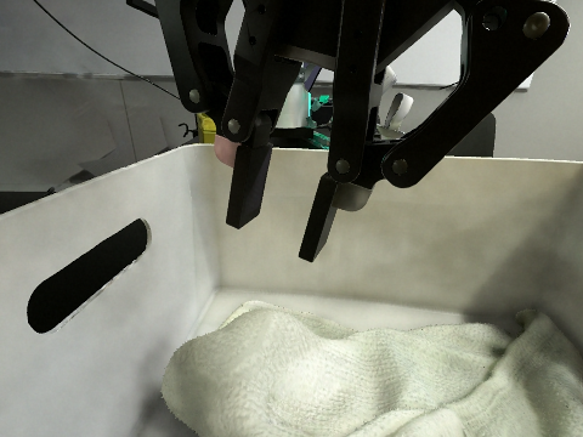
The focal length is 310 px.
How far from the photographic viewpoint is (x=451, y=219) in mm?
290

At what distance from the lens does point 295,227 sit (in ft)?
1.054

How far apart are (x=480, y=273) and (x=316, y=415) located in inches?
8.73

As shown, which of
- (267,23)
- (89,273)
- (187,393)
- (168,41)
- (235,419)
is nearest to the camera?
(267,23)

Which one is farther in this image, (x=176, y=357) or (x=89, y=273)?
(x=89, y=273)

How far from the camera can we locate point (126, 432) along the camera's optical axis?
208 mm

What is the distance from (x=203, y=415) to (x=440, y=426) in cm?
13.4

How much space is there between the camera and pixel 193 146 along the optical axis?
0.297 metres

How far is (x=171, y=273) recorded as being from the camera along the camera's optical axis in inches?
10.47

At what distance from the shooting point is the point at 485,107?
3.29 inches

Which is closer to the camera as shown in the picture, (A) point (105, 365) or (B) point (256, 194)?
(B) point (256, 194)

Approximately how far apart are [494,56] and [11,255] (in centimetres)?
19.7

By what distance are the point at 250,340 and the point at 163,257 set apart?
0.352ft

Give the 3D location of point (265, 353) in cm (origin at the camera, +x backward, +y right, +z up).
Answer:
(-19.6, -1.6, -8.6)

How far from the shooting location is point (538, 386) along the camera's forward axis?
0.218 m

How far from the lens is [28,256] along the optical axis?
148 mm

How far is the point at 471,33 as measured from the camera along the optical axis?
79 millimetres

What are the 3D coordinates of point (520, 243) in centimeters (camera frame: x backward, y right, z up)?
(-28.9, 22.5, -2.4)

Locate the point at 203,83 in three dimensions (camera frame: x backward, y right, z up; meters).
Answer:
(-0.116, -0.033, 0.051)

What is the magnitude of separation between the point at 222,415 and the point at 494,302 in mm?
286

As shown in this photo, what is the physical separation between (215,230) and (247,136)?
22.6cm

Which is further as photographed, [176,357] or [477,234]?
[477,234]

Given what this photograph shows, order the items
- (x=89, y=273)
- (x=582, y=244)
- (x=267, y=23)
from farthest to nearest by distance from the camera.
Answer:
(x=89, y=273), (x=582, y=244), (x=267, y=23)
